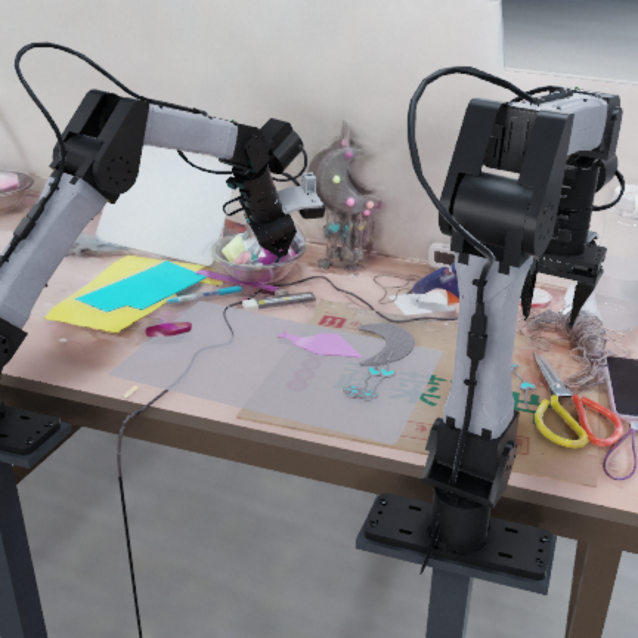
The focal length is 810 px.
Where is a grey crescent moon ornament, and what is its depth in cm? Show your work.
Pixel: (335, 182)
Opposite edges: (336, 139), (353, 274)
Size in pixels = sqrt((353 - 336)**2 + (274 - 139)**2) = 136 px
Actual size ~ 24.8 cm
Depth = focal length * actual size / size in pixels = 810 * 24.8 / 136 = 147.7 cm
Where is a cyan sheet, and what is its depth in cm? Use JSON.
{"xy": [175, 281], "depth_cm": 141.4}
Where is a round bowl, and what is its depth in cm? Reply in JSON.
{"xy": [259, 276], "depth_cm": 141.1}
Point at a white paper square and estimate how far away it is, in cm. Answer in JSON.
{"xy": [405, 306], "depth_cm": 139.6}
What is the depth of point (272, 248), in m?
1.400
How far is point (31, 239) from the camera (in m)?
0.986
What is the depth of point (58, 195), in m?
1.003
